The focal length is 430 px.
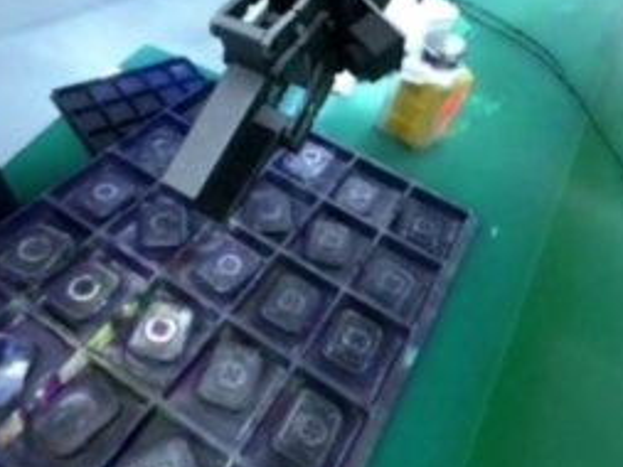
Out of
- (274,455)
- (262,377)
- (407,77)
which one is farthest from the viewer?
(407,77)

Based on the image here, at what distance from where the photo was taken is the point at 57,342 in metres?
0.292

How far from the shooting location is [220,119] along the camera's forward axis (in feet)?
0.673

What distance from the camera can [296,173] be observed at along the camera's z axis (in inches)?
16.96

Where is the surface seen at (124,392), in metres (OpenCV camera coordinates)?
(-0.130, 0.110, 0.280)

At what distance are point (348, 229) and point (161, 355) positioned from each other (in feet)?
0.669

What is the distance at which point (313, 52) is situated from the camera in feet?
0.795

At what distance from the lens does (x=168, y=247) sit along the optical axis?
1.145 ft

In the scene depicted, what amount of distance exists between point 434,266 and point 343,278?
0.274 ft

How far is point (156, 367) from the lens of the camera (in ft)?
0.967

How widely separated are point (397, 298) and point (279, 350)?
0.112m

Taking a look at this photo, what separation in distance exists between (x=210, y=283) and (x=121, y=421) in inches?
4.57

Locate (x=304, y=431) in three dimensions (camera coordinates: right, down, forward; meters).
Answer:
(-0.006, 0.132, 0.276)

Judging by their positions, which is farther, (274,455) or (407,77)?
(407,77)

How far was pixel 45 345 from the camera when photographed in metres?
0.289

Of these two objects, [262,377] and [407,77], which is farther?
[407,77]

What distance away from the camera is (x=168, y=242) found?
0.349 metres

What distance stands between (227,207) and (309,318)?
0.444 feet

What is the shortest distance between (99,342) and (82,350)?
0.051 feet

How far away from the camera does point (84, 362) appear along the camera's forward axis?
28.6 centimetres

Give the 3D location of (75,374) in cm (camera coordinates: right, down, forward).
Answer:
(-16.5, 9.8, 28.0)

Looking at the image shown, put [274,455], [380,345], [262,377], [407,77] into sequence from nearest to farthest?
1. [274,455]
2. [262,377]
3. [380,345]
4. [407,77]
